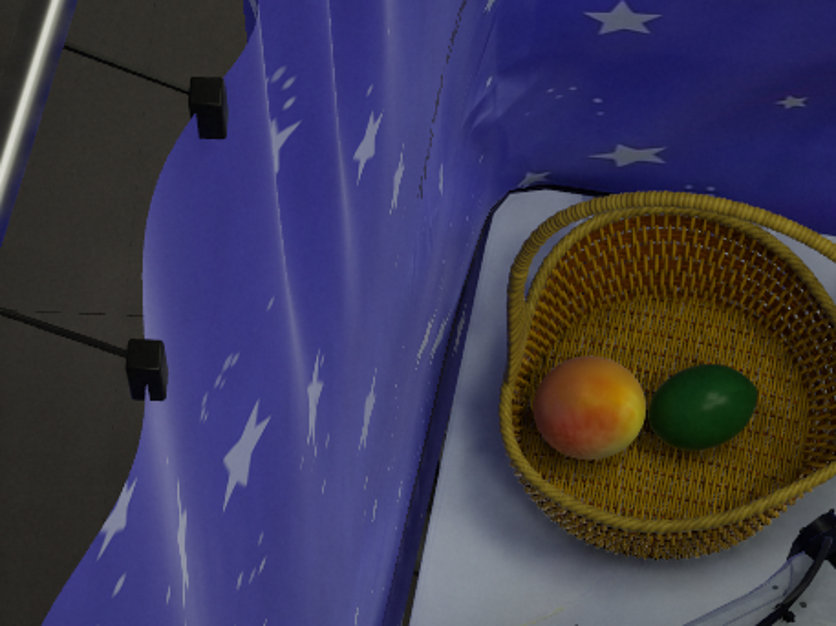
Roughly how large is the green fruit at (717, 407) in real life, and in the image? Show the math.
Actual size ≈ 7.1 cm
Opposite edges: (649, 407), (755, 407)
Apparent size = 755 − 649 = 106 px
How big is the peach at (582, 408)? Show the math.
Actual size ≈ 7.6 cm
Opposite edges: (532, 408), (645, 408)
Apparent size = 645 − 532 = 113 px
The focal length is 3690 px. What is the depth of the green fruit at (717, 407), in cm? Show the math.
Depth = focal length × actual size ÷ apparent size = 3690 × 7.1 ÷ 106 = 247.2 cm
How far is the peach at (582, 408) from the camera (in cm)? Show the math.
Depth = focal length × actual size ÷ apparent size = 3690 × 7.6 ÷ 113 = 248.2 cm
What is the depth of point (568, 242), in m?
2.517
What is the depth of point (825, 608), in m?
2.073
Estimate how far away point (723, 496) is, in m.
2.510
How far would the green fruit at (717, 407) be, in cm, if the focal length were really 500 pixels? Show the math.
Depth = focal length × actual size ÷ apparent size = 500 × 7.1 ÷ 106 = 33.5 cm
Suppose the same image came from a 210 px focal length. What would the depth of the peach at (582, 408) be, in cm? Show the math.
Depth = focal length × actual size ÷ apparent size = 210 × 7.6 ÷ 113 = 14.1 cm
